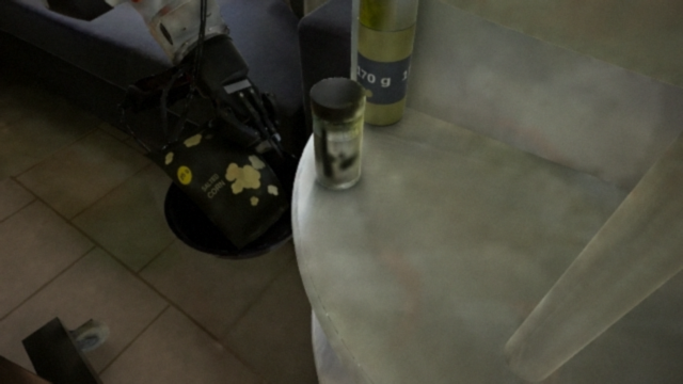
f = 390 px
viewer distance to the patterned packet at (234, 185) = 19.4 inches
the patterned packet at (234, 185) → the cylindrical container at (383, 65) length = 9.6 inches
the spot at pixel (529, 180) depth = 14.6 inches
